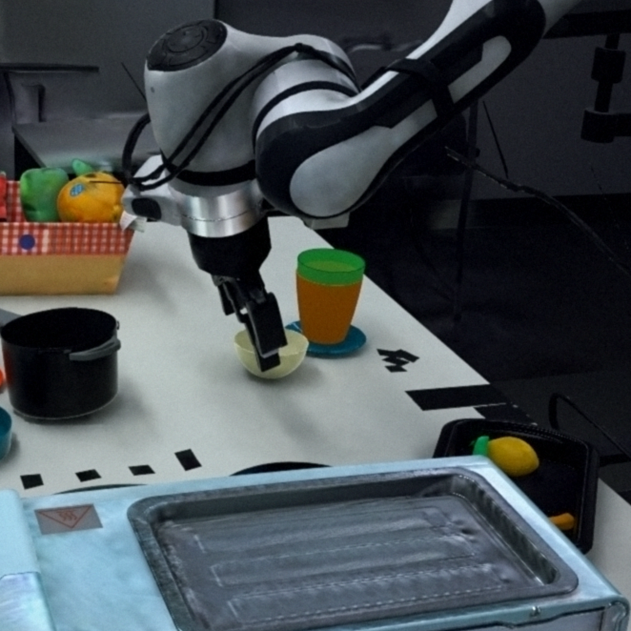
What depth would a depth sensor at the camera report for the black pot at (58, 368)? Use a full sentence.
The estimated depth of the black pot at (58, 368) from the camera is 1.30 metres.
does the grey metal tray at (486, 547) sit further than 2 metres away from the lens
No.
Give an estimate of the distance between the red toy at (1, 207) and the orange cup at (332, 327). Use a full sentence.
Between the red toy at (1, 207) and the orange cup at (332, 327), the distance is 0.46 metres.
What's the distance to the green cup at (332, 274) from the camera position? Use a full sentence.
The camera sees the green cup at (332, 274) at a depth of 1.51 metres.
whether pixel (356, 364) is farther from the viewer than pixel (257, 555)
Yes.
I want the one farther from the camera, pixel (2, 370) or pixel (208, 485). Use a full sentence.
Checking pixel (2, 370) against pixel (208, 485), the farther from the camera turns out to be pixel (2, 370).
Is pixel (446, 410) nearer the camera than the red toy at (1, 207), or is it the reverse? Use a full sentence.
Comparing pixel (446, 410) and the red toy at (1, 207), the smaller distance from the camera belongs to pixel (446, 410).
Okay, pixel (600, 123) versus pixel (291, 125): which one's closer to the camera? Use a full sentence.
Of pixel (600, 123) and pixel (291, 125), the camera is closer to pixel (291, 125).
